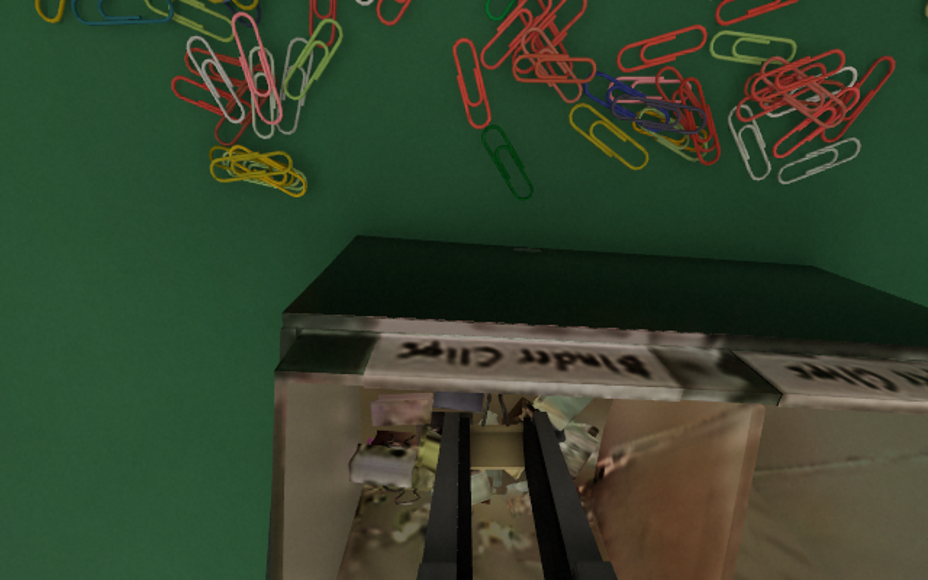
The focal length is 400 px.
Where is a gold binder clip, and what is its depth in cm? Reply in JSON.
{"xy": [492, 450], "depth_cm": 11.6}
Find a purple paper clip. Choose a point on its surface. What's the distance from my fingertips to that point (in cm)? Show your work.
Where the fingertips would meet: at (495, 432), depth: about 11.8 cm
Purple paper clip: at (641, 121), depth: about 13.1 cm
Ahead = object depth - fingertip depth = 13.1 - 11.8 = 1.3 cm
Right of the fingertips: about 4.9 cm
Down from the fingertips: about -9.7 cm
Total distance = sqrt(ahead^2 + right^2 + down^2) = sqrt(1.3^2 + 4.9^2 + (-9.7)^2) = 10.9 cm
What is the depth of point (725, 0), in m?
0.123
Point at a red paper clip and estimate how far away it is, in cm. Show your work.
Pixel: (699, 26)
Edges: (616, 62), (707, 35)
Size in the image = sqrt((707 - 616)^2 + (62 - 35)^2) = 95 px
True size: about 2.9 cm
Distance from the camera = focal length * true size / size in the image = 400 * 2.9 / 95 = 12.2 cm
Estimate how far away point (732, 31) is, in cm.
12.7
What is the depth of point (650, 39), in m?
0.127
